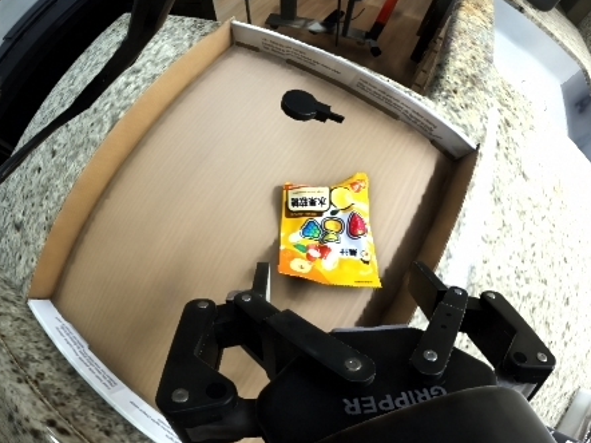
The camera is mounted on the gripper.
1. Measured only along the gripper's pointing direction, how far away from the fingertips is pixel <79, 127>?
About 14.4 centimetres
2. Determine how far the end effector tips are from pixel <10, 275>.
About 44.2 centimetres
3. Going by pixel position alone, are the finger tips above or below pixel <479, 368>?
Above
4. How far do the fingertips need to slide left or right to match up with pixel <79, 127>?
32.1 centimetres to the left
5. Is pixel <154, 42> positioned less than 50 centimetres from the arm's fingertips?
Yes
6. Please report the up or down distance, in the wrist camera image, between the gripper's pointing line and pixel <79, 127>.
13.2 centimetres up
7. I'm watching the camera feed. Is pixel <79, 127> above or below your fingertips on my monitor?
Above
